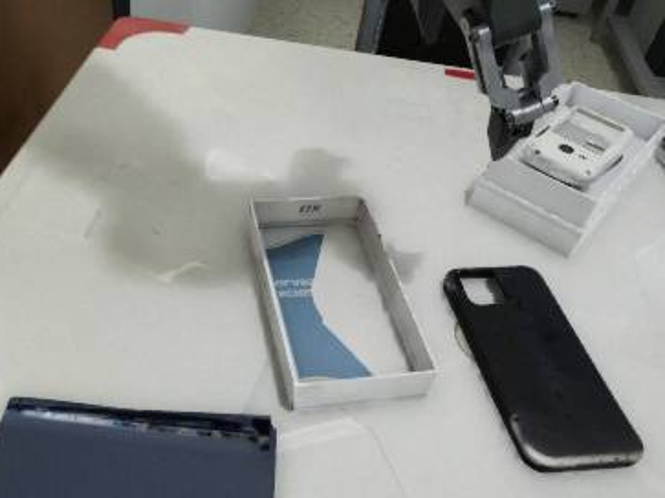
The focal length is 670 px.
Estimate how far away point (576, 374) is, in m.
0.424
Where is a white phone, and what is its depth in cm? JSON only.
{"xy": [585, 162], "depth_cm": 52.4}
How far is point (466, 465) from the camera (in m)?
0.387
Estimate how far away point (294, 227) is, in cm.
52.3
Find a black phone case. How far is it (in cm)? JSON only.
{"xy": [561, 416], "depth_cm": 40.1}
